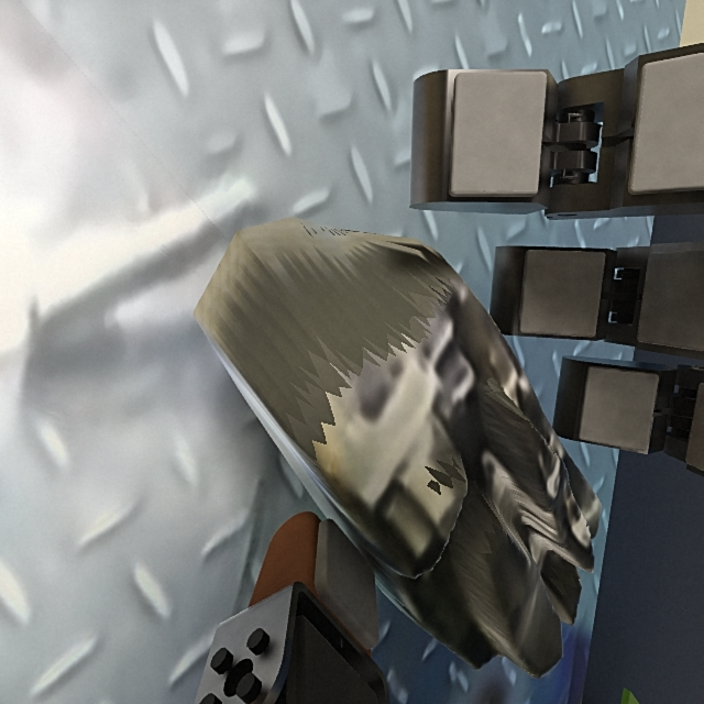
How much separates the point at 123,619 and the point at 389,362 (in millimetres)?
131

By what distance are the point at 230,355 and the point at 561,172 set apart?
9.3cm

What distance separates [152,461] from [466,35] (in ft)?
0.845

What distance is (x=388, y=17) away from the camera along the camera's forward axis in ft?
0.712

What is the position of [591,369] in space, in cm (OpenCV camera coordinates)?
(8.2, 0.6, 15.8)

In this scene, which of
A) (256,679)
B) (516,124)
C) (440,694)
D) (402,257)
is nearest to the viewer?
(256,679)

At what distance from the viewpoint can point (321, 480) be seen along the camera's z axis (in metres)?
0.110

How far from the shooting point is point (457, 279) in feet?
0.420

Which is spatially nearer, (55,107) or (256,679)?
(256,679)

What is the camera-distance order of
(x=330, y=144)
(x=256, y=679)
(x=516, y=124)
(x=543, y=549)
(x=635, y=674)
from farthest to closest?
(x=635, y=674), (x=330, y=144), (x=543, y=549), (x=516, y=124), (x=256, y=679)

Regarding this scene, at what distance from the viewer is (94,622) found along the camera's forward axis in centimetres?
15.2

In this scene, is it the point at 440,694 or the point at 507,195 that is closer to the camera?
the point at 507,195

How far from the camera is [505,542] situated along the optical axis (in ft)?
0.408

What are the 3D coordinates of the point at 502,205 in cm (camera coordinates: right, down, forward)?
(3.7, -3.6, 11.3)

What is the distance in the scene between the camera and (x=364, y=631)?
0.339 ft

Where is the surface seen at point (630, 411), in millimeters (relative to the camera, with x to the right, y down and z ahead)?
(93, 20, 154)

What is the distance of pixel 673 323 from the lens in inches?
5.02

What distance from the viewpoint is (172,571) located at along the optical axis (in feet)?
0.542

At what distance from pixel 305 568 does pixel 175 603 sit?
0.090 m

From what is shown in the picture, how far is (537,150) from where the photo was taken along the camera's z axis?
0.340 ft

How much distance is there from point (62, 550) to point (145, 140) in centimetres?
13.8

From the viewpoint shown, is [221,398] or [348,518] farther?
[221,398]

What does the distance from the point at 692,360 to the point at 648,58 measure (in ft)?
1.511
